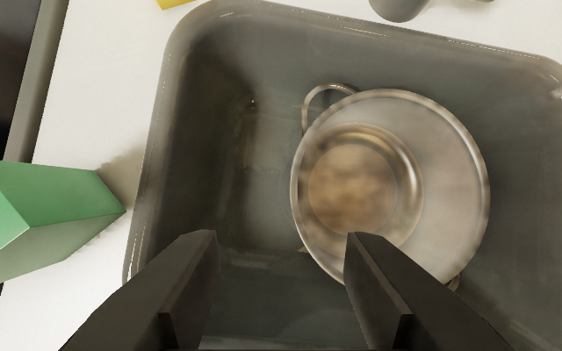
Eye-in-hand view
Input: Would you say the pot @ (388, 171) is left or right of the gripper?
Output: right
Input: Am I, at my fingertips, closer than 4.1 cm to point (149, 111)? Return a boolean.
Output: false
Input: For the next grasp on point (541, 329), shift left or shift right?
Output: right
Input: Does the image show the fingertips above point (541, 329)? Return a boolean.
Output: true
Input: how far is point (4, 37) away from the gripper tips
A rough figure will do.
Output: about 17 cm
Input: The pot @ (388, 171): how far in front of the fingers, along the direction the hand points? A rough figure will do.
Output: about 9 cm
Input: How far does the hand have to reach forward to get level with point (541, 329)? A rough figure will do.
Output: about 1 cm
